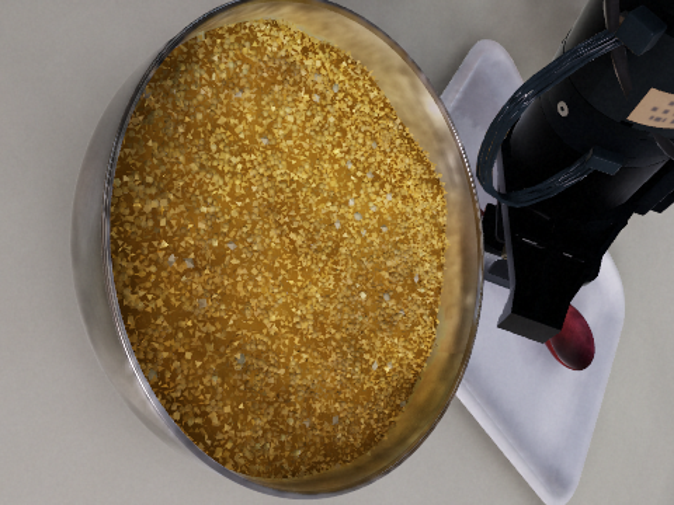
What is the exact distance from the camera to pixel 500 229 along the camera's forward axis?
0.257m

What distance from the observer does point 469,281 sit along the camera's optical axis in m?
0.229

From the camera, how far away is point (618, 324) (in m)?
0.460

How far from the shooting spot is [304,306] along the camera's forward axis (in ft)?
0.593

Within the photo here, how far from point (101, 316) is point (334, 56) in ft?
0.392

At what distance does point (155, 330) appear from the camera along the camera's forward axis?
0.149 m

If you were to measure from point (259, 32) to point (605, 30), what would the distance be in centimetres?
10.3

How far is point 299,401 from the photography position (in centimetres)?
17.9

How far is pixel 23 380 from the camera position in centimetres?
18.0

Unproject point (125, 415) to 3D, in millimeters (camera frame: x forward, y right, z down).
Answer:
(202, -74, 57)

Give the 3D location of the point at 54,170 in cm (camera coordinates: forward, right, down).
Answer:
(19.0, -9.3, -2.7)

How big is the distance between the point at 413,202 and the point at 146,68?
113 millimetres

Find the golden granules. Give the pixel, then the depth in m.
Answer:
(229,334), 0.163 m

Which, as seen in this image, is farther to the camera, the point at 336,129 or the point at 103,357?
the point at 336,129

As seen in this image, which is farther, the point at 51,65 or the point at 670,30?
the point at 51,65

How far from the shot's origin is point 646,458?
51.2 cm

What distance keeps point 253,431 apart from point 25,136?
0.118 meters
